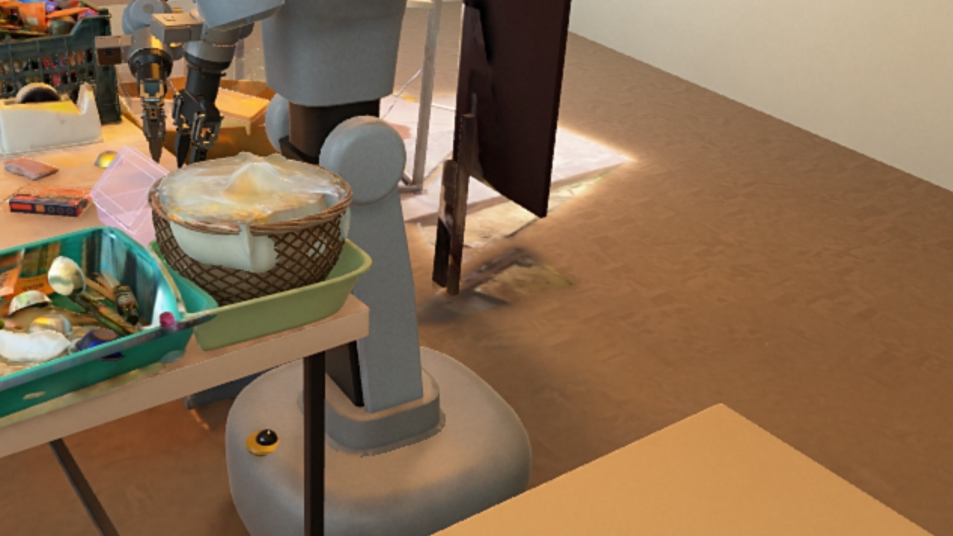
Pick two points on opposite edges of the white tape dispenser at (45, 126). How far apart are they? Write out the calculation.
Physical span ≈ 9.3 cm
Opposite edges: (41, 102), (50, 150)
Span in the image = sqrt((50 - 41)^2 + (150 - 102)^2) = 49 px
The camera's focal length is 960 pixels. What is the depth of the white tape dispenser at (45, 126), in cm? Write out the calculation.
Depth = focal length * physical span / span in the image = 960 * 9.3 / 49 = 182.2 cm
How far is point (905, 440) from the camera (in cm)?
233.2
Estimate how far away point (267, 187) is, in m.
1.281
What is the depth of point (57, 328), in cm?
119.7
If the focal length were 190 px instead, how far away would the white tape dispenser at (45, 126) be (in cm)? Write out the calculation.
Depth = focal length * physical span / span in the image = 190 * 9.3 / 49 = 36.1 cm
